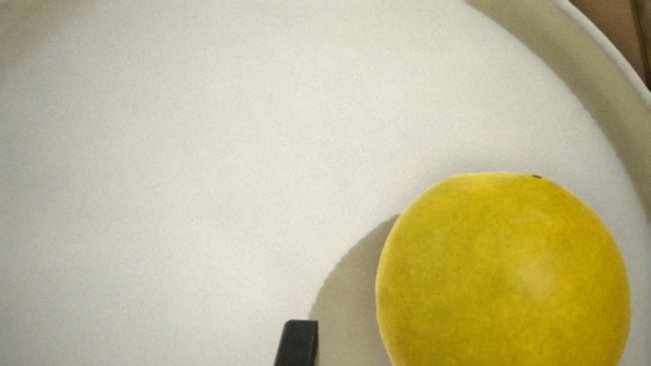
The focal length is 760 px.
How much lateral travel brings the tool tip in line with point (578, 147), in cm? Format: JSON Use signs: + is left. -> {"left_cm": -3.0}
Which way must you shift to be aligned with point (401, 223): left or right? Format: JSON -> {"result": "left"}
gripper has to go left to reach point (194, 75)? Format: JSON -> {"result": true}
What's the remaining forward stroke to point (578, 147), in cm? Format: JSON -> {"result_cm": 7.1}
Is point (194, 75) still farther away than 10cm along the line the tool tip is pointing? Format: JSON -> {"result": false}
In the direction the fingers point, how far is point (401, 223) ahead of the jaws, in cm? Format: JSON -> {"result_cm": 3.4}
